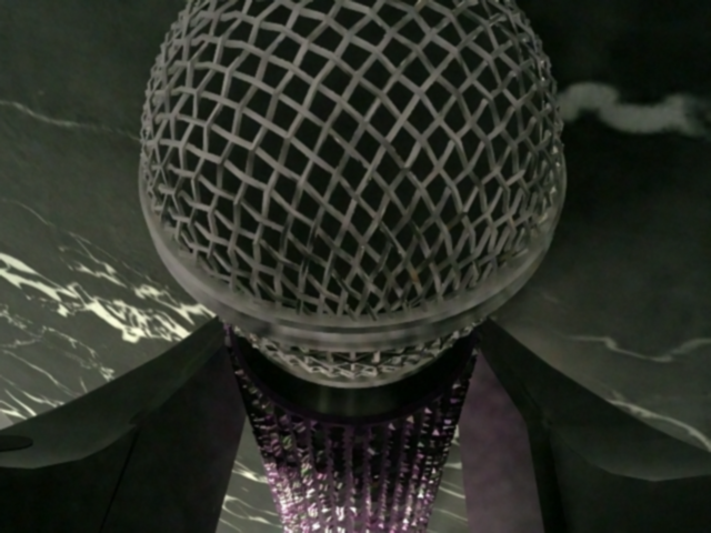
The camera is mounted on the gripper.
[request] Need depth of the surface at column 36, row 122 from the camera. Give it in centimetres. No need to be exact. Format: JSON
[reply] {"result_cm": 17}
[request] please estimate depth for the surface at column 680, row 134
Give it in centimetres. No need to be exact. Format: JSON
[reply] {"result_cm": 11}
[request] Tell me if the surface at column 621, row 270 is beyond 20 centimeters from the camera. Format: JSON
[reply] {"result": false}
